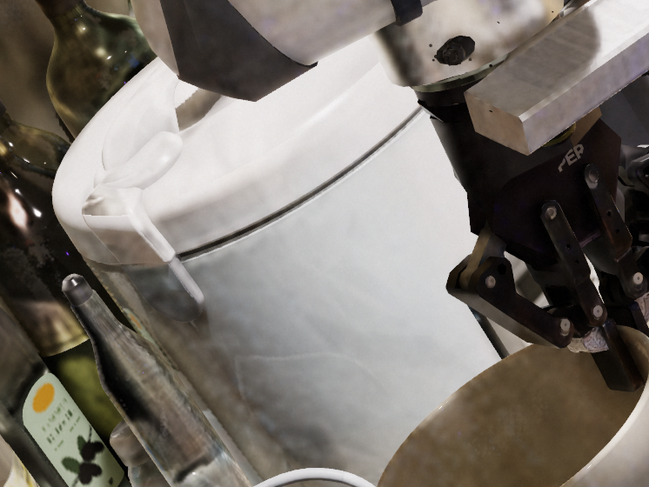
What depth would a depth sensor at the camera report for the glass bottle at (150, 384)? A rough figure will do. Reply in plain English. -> Close to 1.8 m.
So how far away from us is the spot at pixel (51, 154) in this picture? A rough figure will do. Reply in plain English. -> 2.1 m.
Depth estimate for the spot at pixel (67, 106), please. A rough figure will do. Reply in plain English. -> It's roughly 2.2 m from the lens.
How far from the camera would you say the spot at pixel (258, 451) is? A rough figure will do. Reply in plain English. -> That's 1.8 m.
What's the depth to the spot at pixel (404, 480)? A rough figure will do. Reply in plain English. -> It's about 1.6 m away.
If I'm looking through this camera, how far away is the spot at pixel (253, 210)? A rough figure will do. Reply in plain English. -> Roughly 1.7 m from the viewpoint.
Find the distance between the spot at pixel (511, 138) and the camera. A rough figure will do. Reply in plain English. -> The depth is 1.4 m.
